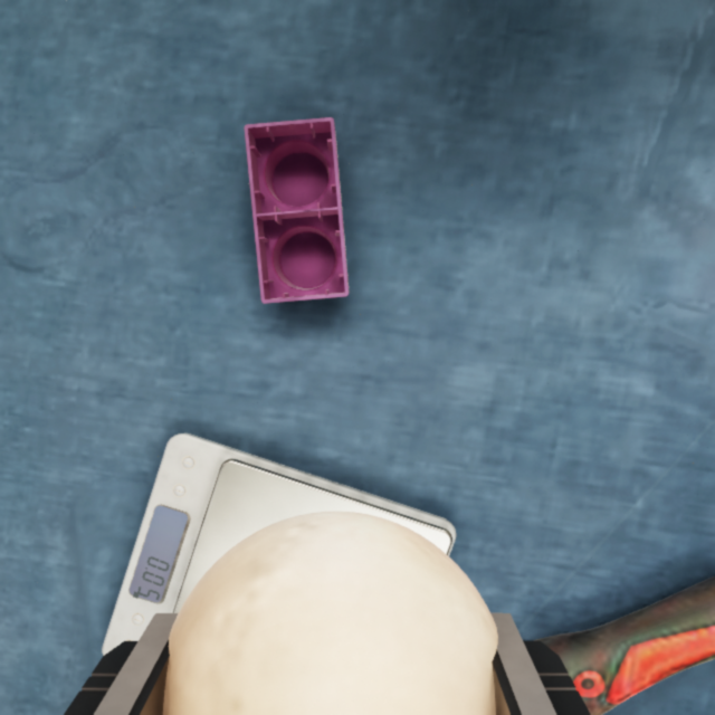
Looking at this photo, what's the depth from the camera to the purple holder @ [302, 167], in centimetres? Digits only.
27.6
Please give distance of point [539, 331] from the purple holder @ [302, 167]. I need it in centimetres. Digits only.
11.7
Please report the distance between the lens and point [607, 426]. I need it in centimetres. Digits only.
28.9
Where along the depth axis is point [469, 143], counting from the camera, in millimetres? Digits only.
277
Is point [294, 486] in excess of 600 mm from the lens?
No.
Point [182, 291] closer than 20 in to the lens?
Yes.
